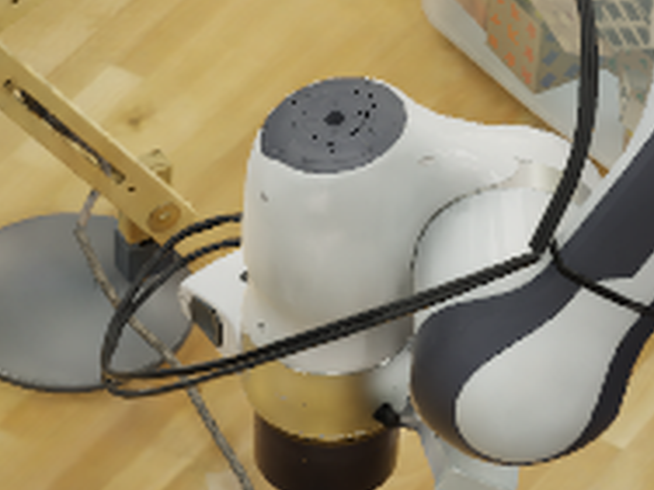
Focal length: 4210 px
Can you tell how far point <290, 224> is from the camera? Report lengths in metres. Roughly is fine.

The depth is 2.0 m.

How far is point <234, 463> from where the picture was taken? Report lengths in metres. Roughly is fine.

That's 2.4 m.

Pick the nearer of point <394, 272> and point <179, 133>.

Point <394, 272> is nearer.

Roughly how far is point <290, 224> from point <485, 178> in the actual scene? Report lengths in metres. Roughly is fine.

The distance is about 0.1 m.

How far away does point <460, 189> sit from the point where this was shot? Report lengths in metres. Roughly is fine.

Point <460, 189> sits about 2.0 m away.

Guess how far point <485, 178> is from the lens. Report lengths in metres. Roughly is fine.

Somewhere near 2.0 m.

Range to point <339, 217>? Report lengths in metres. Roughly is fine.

Roughly 2.0 m from the viewpoint.

